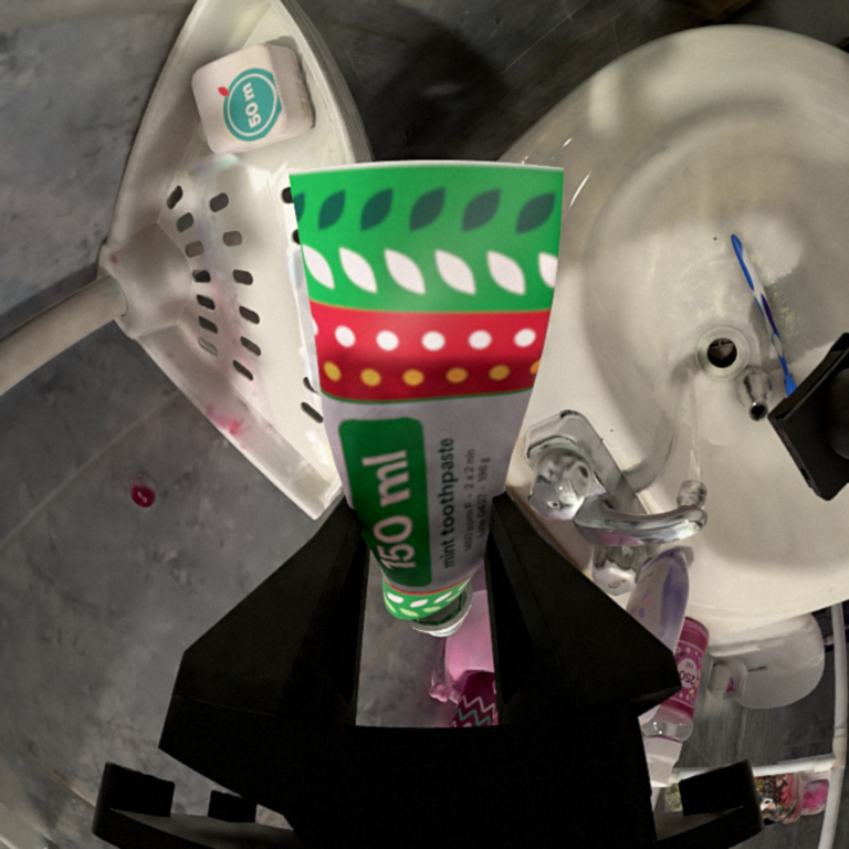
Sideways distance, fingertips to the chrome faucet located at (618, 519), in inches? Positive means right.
5.5

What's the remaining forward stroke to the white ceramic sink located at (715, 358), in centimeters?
25.0

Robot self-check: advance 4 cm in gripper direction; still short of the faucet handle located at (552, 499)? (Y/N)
Y

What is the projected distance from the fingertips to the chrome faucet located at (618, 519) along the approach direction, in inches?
3.5

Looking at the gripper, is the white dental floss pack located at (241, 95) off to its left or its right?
left

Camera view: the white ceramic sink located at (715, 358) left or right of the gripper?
right

